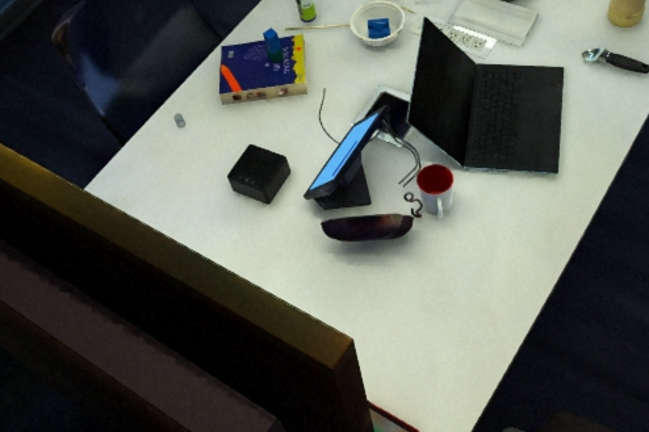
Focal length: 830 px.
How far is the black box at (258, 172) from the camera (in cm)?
213.2
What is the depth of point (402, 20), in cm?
230.6
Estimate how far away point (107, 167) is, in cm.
227.4
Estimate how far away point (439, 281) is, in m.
1.95
